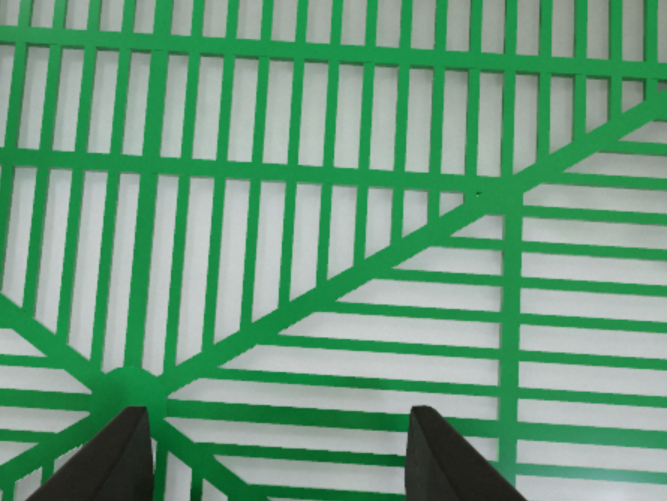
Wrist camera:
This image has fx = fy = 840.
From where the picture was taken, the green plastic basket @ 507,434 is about 13.3 centimetres away.
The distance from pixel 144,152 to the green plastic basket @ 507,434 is 7.4 centimetres.
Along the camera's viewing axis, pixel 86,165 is 13.6 centimetres out.
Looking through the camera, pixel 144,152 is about 13.7 centimetres away.
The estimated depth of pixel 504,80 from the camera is 14.2 centimetres.
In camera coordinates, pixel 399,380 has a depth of 13.3 centimetres.
